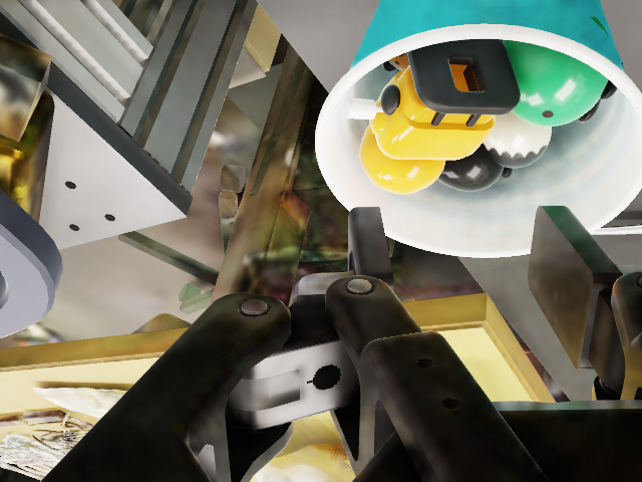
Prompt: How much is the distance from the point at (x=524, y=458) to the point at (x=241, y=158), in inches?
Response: 59.2 in.

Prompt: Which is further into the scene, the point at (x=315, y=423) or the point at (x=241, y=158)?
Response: The point at (x=241, y=158).

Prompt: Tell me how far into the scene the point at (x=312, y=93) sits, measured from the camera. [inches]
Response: 41.3 in.

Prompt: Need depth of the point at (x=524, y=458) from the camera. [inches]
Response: 3.2 in.

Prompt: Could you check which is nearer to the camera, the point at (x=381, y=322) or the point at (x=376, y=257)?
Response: The point at (x=381, y=322).

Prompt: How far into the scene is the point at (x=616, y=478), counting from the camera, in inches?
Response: 3.4 in.

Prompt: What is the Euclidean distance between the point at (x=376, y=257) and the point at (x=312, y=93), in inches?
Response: 36.8 in.

